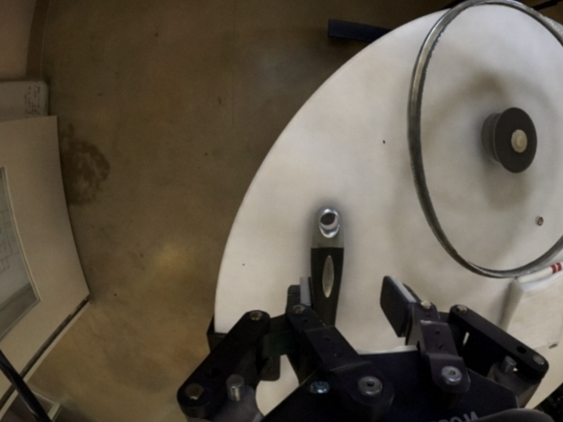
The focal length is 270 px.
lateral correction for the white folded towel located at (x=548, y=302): right
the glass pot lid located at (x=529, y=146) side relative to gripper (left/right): right
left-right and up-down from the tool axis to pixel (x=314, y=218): left: 2 centimetres, up: 3 centimetres
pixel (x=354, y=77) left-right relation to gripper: right
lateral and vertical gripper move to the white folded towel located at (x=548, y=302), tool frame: right: 33 centimetres, down: 7 centimetres
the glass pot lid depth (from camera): 16 centimetres
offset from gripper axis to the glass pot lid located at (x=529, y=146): right: 18 centimetres, up: 11 centimetres
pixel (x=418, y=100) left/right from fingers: right: 5 centimetres
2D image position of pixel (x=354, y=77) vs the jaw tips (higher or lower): higher
